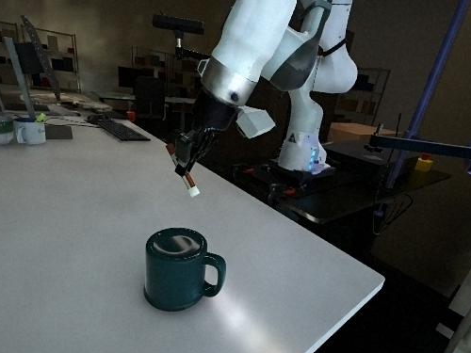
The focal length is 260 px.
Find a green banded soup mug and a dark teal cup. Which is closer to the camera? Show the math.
Green banded soup mug: pixel (1, 131), depth ≈ 99.5 cm
Dark teal cup: pixel (166, 251), depth ≈ 39.1 cm
Compare the depths: 39.1 < 99.5
Closer: dark teal cup
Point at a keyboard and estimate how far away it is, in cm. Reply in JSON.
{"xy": [121, 133], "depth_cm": 138.6}
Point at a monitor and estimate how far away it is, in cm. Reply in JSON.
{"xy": [21, 54], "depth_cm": 108.5}
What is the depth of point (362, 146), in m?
1.403
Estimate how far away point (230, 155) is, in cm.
230.1
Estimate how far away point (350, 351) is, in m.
1.303
